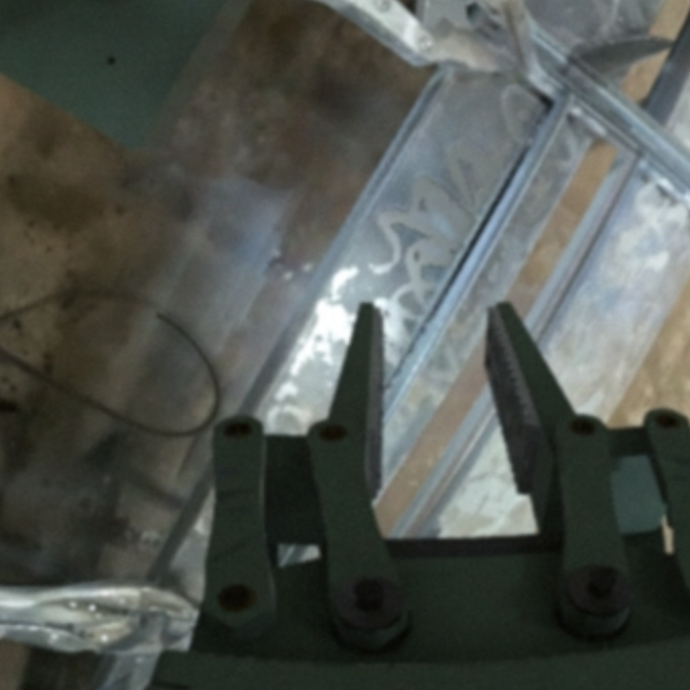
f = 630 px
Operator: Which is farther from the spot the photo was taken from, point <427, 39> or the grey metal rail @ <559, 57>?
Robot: the grey metal rail @ <559, 57>
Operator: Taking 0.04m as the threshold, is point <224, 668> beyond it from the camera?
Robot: yes
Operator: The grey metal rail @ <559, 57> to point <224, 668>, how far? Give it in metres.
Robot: 0.348m
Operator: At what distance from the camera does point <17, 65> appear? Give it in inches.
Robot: 30.2in
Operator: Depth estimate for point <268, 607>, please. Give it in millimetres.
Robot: 90mm
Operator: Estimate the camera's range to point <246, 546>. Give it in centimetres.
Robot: 10.1cm
